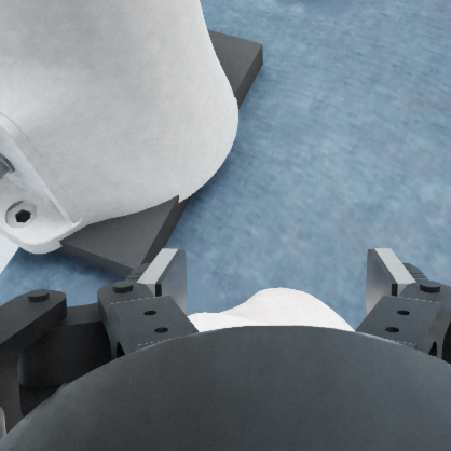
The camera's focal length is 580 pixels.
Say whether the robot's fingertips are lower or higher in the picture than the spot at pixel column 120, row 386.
Higher

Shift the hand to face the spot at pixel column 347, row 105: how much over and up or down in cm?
4.6 cm to the right, 5.0 cm up

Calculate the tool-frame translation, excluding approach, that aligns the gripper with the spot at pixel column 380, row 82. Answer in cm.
6.9 cm to the right, 6.5 cm up

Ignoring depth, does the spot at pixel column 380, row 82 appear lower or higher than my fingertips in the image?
Higher

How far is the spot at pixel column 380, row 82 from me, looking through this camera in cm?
Roughly 38.3 cm

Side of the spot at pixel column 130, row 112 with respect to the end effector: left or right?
Left

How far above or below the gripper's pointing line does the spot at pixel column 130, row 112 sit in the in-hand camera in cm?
5.0 cm up

